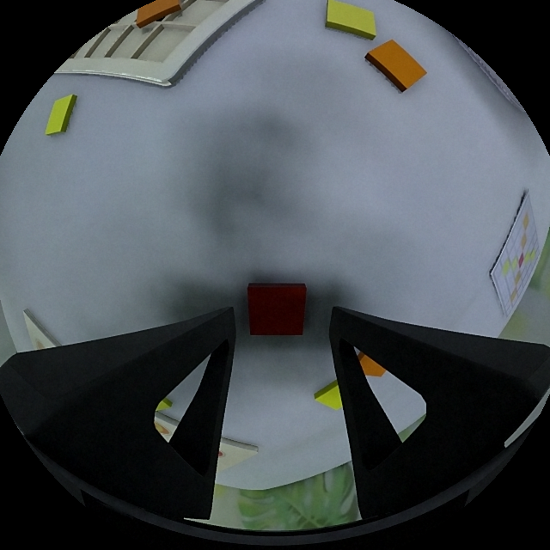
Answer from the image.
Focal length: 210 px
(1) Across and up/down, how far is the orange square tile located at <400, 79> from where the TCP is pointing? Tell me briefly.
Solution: About 5.6 centimetres to the right and 11.5 centimetres up.
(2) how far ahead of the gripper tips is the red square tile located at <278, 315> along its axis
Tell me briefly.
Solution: Close to 0.8 centimetres.
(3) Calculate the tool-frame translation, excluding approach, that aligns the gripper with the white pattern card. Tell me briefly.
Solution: Just 19.4 centimetres to the right and 1.0 centimetres up.
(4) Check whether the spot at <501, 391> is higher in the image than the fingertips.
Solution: No.
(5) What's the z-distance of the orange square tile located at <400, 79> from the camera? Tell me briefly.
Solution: It's roughly 5.2 centimetres from the lens.
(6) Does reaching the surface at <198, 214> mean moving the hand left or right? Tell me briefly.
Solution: The surface at <198, 214>? left.
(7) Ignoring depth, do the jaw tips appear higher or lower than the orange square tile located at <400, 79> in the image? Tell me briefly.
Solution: The jaw tips are lower in the image.
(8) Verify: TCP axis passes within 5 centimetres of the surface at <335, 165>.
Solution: no
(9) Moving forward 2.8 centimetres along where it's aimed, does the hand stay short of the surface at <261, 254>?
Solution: no
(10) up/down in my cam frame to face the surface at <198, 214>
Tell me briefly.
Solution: Up, in its own frame.
